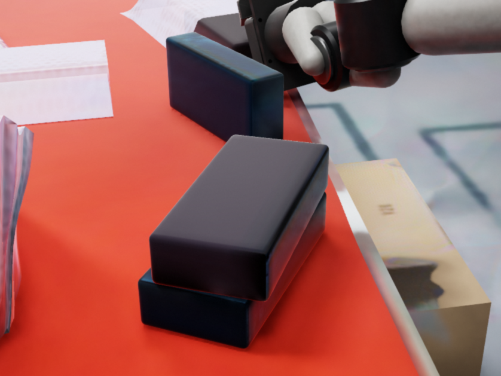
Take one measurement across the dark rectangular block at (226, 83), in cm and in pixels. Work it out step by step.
True size ≈ 7.9 cm
Opposite edges: (205, 129), (241, 54)
Apparent size = √((241 - 205)² + (129 - 54)²) = 83 px
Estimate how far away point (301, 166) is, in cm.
55.6
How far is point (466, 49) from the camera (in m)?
0.631
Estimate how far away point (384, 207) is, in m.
1.640
